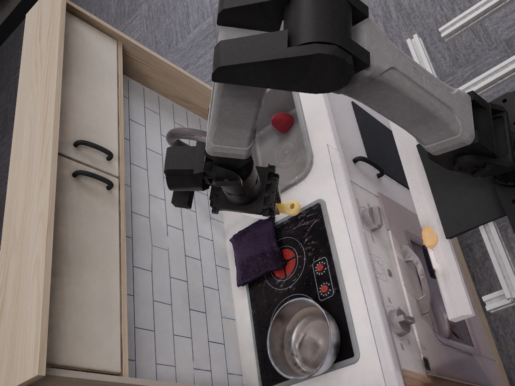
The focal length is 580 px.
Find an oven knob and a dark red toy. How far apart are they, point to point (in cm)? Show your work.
Oven knob: at (400, 327), depth ≈ 85.7 cm
Dark red toy: at (282, 122), depth ≈ 116.2 cm
Difference across the image ≈ 37.9 cm
Depth difference = 116.2 - 85.7 = 30.5 cm
Straight-line distance = sqrt(difference across the image^2 + depth difference^2) = sqrt(37.9^2 + 30.5^2) = 48.6 cm
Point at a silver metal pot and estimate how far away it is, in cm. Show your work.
Position in the image: (315, 330)
Edge pixels: (274, 367), (328, 313)
Apparent size = sqrt((328 - 274)^2 + (367 - 313)^2) = 76 px
Real size ≈ 11.9 cm
Depth = focal length * real size / apparent size = 580 * 11.9 / 76 = 90.8 cm
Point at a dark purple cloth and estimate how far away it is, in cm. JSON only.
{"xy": [253, 250], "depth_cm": 102.1}
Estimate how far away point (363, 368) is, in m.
0.825
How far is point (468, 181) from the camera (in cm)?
79.6
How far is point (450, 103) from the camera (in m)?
0.613
